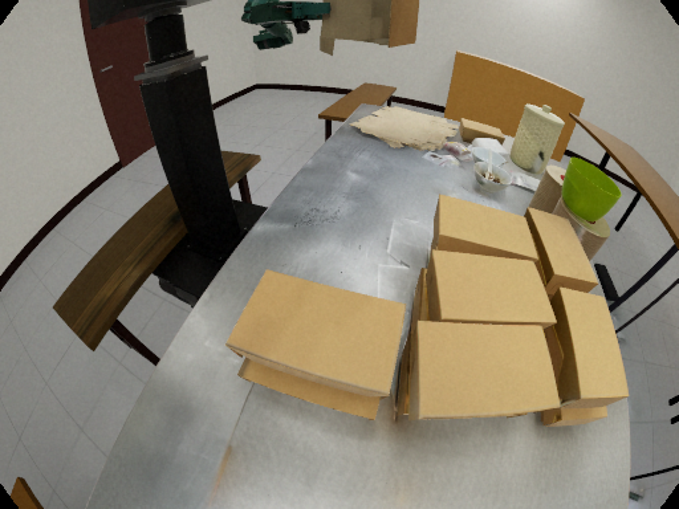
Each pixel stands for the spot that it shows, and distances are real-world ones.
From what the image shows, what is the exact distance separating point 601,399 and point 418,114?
1.008 m

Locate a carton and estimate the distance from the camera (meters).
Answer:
[332,332], 0.237 meters

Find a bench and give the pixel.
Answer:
[96, 292]

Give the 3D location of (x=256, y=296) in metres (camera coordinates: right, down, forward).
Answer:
(-0.079, 0.040, 0.259)

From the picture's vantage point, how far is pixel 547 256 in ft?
1.022

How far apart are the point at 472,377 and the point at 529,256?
0.639ft

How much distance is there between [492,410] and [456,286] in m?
0.130

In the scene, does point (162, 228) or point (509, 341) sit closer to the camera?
point (509, 341)

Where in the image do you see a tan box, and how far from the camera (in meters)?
[471, 131], 0.764 meters

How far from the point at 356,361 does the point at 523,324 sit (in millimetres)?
182

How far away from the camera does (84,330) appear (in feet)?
1.953

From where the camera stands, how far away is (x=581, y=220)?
0.372 m

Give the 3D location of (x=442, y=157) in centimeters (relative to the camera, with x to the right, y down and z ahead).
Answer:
(27.9, -26.5, 70.0)

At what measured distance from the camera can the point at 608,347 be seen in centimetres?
21.1

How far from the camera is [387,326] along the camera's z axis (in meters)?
0.242

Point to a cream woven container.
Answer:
[540, 149]

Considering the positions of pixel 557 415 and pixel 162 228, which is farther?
pixel 162 228

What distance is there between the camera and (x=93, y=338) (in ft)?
1.918

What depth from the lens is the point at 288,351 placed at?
22.3cm

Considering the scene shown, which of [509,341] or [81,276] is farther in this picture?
[81,276]

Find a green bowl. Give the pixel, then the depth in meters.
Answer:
[601, 195], 0.315 meters

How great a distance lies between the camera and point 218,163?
75.1 centimetres
